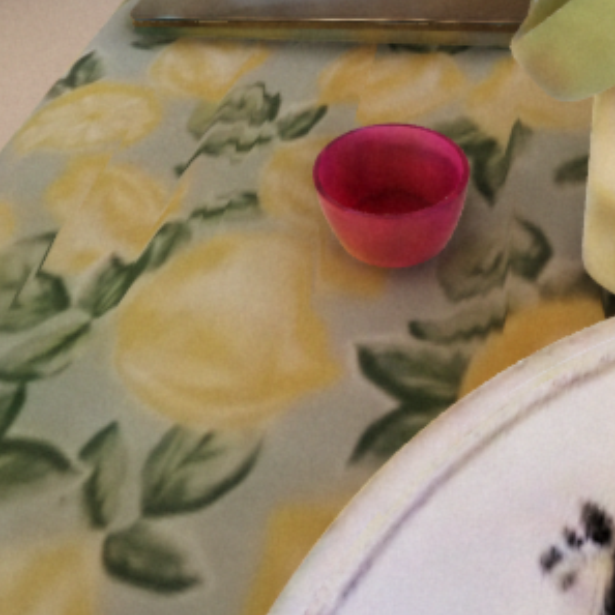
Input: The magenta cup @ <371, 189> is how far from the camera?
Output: 32.7 centimeters
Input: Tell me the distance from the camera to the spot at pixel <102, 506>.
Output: 24.7 centimeters
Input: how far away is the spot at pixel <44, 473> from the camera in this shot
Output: 25.7 centimeters
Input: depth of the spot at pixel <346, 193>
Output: 32.1 centimeters
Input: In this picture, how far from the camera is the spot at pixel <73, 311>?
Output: 30.5 centimeters
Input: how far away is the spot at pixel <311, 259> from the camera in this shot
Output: 31.1 centimeters
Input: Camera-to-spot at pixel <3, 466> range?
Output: 26.0 centimeters
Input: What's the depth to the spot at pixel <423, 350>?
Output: 27.5 centimeters
